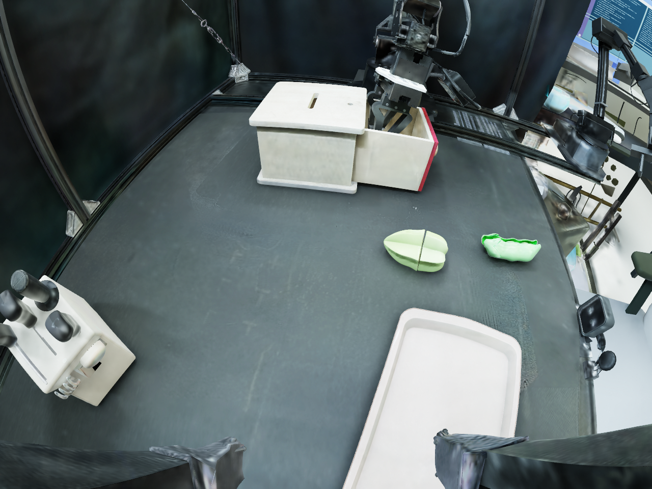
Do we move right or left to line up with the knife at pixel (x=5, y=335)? left
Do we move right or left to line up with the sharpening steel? left
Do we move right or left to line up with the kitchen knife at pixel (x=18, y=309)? left
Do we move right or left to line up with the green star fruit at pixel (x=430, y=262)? right
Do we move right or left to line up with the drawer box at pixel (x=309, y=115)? left
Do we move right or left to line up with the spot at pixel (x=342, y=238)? right
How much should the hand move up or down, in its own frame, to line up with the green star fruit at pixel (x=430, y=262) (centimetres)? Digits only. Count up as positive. 7.3
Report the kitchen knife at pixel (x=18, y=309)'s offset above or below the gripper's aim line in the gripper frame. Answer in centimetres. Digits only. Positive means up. 2.6
